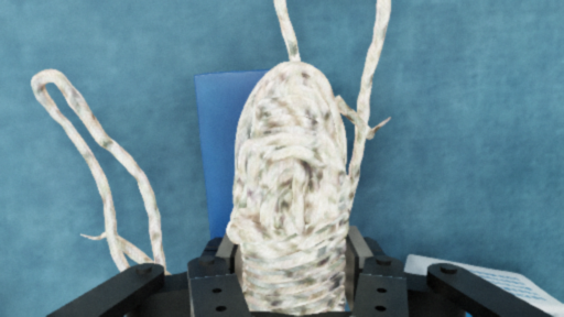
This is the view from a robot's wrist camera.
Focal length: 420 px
Prompt: When you look at this photo, can you tell me which of the two, the spot at [310, 291] or the spot at [154, 305], is positioned farther away from the camera that took it? Return JSON.
Response: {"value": "spot at [310, 291]"}

Prompt: From this vantage point, how far off is the beige braided rope @ [278, 159] in cm? Return JSON.
Response: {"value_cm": 13.6}

Prompt: Using depth, how far is the beige braided rope @ [278, 159] from the spot at [184, 285] in cm? Return JSON.
Response: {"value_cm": 4.9}

